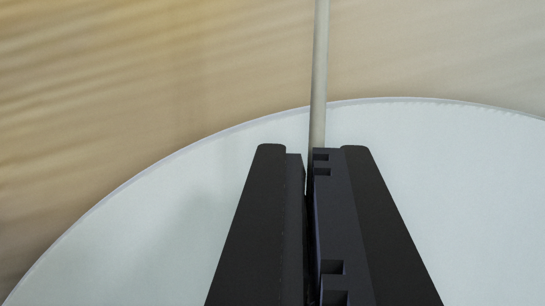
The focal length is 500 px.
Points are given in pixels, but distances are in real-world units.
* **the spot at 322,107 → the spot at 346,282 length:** 2.9 cm
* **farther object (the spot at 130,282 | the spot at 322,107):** the spot at 130,282
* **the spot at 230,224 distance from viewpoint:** 10.2 cm
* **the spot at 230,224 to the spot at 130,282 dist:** 2.4 cm
